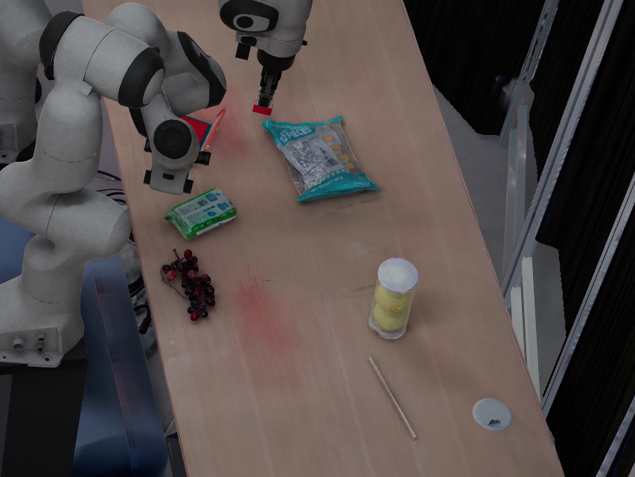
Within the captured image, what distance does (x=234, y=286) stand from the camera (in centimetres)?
454.1

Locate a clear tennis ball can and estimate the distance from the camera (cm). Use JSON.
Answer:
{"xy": [386, 308], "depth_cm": 444.4}

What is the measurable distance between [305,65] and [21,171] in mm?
1040

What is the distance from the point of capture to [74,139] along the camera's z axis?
391.0 centimetres

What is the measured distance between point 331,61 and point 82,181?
110.6 cm

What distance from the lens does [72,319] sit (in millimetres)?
4304

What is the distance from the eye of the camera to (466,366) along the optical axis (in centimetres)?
450.9

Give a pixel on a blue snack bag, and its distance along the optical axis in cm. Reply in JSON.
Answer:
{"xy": [335, 168], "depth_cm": 472.9}

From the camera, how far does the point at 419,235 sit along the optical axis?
4.705m

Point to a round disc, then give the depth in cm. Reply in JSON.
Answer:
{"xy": [498, 420], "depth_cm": 443.7}

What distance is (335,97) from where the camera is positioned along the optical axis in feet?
16.120

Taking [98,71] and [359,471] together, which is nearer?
[98,71]

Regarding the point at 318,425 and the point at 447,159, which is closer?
the point at 318,425

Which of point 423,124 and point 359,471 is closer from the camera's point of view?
point 359,471

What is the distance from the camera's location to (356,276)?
4.609 metres

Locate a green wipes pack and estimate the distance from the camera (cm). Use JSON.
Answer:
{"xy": [199, 217], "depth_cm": 458.9}

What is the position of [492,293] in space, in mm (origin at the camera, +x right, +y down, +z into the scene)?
(344, 108, 4639)

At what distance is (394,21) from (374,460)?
116.0 centimetres

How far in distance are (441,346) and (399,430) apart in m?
0.225

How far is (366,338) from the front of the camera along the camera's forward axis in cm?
451.2

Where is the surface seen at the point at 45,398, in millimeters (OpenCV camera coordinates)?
(-510, 300, 4434)
